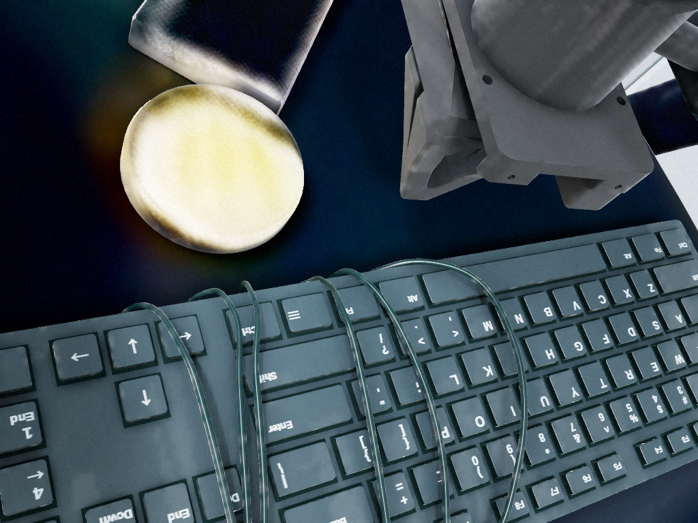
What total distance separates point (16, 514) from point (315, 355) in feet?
0.397

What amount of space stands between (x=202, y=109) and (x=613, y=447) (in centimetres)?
24.7

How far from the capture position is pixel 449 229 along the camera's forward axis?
0.375m

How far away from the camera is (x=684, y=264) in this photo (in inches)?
15.99

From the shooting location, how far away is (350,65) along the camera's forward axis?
15.66 inches

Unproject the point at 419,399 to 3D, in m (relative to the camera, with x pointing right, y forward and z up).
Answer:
(0.030, 0.303, -0.059)

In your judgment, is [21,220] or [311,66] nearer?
[21,220]

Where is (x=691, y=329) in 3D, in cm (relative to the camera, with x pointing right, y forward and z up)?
(18.8, 39.0, -3.7)

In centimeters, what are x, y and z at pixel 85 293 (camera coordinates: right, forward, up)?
(-10.6, 28.7, -1.3)

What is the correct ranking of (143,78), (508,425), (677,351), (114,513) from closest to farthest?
(114,513) → (508,425) → (143,78) → (677,351)

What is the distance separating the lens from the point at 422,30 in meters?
0.263

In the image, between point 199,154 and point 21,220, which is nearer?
point 21,220

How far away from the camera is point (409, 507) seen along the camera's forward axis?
28.0cm

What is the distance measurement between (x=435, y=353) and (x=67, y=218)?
0.169 m

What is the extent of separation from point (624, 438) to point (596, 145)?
0.169 meters

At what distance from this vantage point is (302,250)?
33.5 cm

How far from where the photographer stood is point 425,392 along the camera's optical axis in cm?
29.8

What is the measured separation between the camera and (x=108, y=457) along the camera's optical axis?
0.248 m

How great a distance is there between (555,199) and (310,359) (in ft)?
0.661

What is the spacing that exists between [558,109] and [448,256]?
0.460 ft

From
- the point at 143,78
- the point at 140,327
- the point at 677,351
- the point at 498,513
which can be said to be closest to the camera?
the point at 140,327

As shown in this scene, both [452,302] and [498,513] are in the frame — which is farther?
[452,302]

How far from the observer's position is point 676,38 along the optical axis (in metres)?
0.249
